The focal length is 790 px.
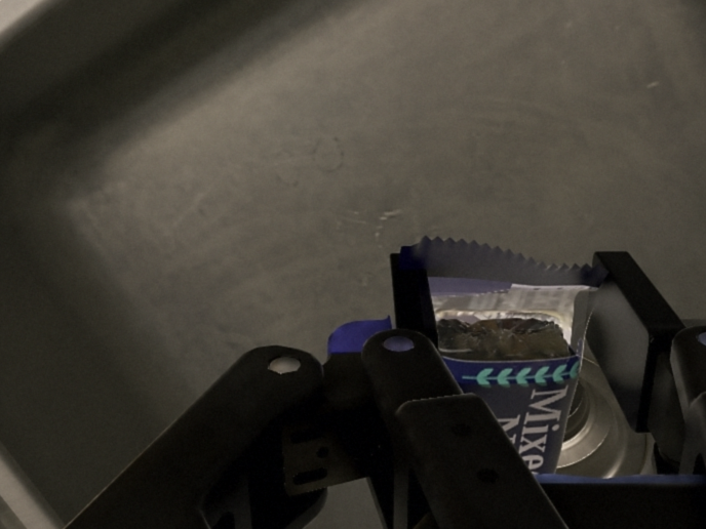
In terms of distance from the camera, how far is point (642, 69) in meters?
0.333

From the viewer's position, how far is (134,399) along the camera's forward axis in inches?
16.68

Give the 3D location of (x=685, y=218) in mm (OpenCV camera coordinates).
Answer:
(148, -20, 353)

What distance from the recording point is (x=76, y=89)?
1.227ft

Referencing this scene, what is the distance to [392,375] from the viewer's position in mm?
118

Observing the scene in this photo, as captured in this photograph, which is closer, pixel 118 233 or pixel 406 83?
pixel 406 83

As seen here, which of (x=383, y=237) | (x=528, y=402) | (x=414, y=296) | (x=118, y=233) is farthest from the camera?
(x=118, y=233)

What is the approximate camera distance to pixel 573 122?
35.0 centimetres

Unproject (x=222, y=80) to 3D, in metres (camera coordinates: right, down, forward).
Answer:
(-0.062, -0.088, 0.377)

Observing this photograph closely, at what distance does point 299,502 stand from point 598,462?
1.159 feet

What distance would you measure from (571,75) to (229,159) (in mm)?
166

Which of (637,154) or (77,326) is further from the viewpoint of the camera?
(77,326)

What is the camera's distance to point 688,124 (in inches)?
13.24

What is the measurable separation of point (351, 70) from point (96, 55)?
4.46 inches

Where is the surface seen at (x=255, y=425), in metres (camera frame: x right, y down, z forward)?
(-0.013, 0.022, 0.108)

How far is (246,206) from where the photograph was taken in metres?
0.404

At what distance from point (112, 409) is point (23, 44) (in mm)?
201

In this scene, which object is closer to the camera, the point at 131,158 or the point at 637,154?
the point at 637,154

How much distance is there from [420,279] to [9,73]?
0.221 m

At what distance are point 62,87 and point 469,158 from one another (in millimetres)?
192

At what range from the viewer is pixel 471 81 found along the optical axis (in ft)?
1.156

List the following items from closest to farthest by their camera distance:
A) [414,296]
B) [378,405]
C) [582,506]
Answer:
[582,506]
[378,405]
[414,296]

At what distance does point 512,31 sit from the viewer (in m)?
0.340
